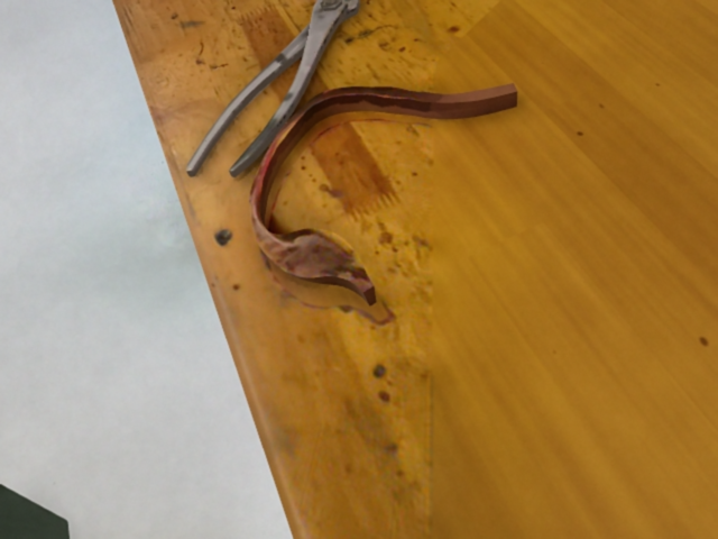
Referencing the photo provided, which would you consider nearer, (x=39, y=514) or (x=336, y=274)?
(x=336, y=274)

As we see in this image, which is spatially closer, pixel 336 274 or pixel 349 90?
pixel 336 274

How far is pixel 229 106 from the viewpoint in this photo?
42.2 centimetres

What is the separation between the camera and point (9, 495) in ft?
3.60

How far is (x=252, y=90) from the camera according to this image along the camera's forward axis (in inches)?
16.86

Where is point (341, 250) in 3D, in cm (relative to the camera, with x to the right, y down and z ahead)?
(-0.8, -0.9, 32.5)

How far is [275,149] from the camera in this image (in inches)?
14.87

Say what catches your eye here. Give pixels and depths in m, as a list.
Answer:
- silver pliers (318, 29): 0.447 m
- brown strap (323, 264): 0.322 m

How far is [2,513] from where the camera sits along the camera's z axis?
3.473ft

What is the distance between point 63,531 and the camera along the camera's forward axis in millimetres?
1217

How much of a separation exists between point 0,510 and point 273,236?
97.3 cm

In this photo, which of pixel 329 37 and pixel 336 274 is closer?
pixel 336 274

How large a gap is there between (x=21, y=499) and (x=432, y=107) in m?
1.08

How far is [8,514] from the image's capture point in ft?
3.52

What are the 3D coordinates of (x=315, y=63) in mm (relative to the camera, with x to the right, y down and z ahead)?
(-28, -133, 431)

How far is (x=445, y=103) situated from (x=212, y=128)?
144mm

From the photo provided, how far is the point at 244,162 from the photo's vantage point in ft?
1.26

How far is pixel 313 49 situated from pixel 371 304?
0.659 feet
